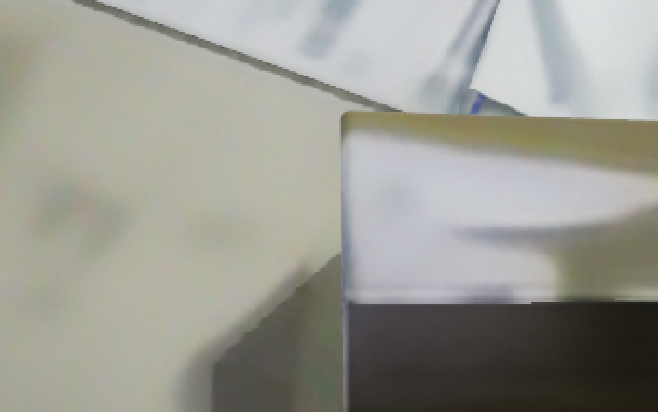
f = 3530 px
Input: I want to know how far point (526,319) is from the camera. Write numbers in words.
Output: eight hundred thirty-seven millimetres
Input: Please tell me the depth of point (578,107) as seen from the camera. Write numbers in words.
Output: nine hundred twenty-seven millimetres
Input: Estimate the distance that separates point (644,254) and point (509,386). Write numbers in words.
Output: fifty-one millimetres
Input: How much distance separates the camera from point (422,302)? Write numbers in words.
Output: eight hundred thirty-two millimetres
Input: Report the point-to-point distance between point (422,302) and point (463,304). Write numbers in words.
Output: ten millimetres
